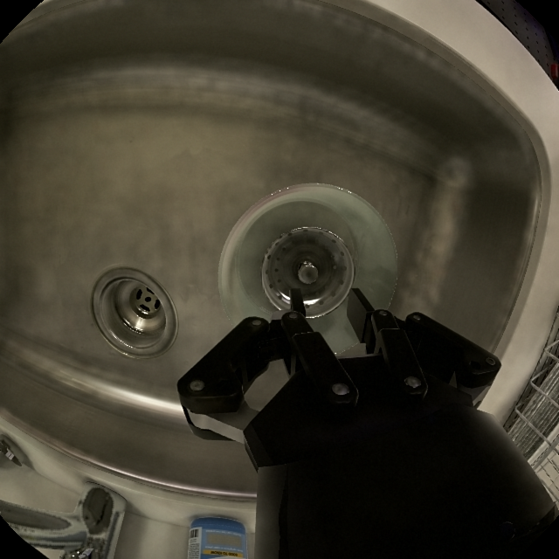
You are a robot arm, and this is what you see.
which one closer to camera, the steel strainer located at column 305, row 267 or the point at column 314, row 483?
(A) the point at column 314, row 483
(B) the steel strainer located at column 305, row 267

(A)

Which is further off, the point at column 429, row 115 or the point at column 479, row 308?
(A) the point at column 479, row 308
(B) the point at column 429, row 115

(A)

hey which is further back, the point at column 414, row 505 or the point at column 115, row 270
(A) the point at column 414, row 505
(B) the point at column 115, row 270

(B)

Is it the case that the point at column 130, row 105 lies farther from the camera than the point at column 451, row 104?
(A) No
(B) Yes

(B)

